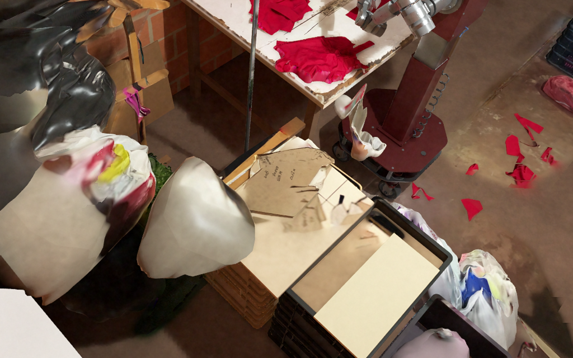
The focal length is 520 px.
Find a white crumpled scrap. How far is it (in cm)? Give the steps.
Position in the image: (376, 147)
Edge pixels: (351, 99), (369, 155)
Apparent size = sqrt((369 - 351)^2 + (155 - 99)^2) = 59 px
Physical size ≈ 29.5 cm
Depth = focal length * physical size / apparent size = 520 * 29.5 / 59 = 260.0 cm
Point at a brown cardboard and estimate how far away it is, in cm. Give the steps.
Position in the image: (299, 167)
Edge pixels: (260, 166), (314, 195)
Apparent size = sqrt((314 - 260)^2 + (195 - 166)^2) = 61 px
Physical size ≈ 25.8 cm
Depth = focal length * physical size / apparent size = 520 * 25.8 / 61 = 219.9 cm
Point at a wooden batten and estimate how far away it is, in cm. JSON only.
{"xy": [235, 167], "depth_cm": 219.1}
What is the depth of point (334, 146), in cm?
303.4
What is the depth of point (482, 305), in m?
2.398
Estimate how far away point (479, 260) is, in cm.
266.6
